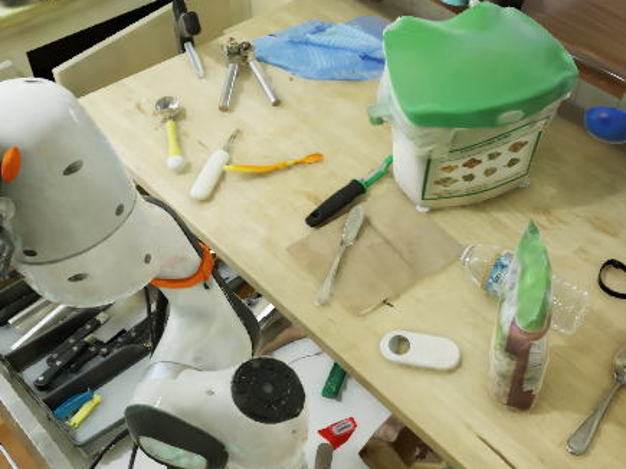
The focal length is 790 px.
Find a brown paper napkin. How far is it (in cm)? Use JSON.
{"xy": [422, 248], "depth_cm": 114.4}
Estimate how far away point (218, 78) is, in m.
1.42
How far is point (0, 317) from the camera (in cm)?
123.8
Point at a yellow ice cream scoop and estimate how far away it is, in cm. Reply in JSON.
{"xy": [167, 107], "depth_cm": 134.9}
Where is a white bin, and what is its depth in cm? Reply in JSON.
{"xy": [462, 76], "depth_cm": 105.3}
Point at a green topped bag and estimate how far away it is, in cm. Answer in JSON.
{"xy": [508, 363], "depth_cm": 90.2}
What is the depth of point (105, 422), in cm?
113.8
